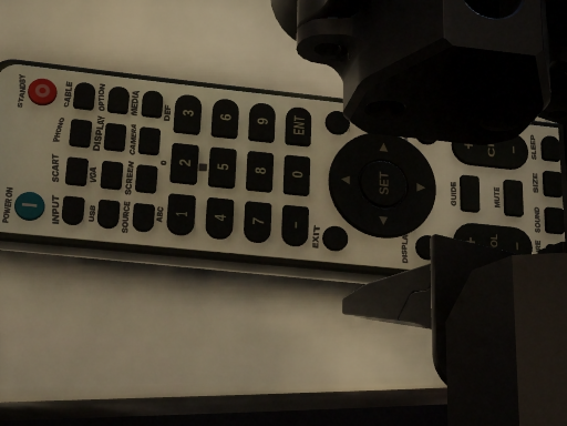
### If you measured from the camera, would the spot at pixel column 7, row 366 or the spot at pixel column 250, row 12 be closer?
The spot at pixel column 7, row 366

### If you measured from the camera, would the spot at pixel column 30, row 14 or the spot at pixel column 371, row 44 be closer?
The spot at pixel column 371, row 44

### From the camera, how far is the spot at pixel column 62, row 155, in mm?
Approximately 292 millimetres

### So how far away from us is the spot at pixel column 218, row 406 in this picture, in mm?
Approximately 316 millimetres

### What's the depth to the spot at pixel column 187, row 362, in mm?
Approximately 302 millimetres

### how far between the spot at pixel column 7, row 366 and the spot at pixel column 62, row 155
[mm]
Approximately 55 millimetres

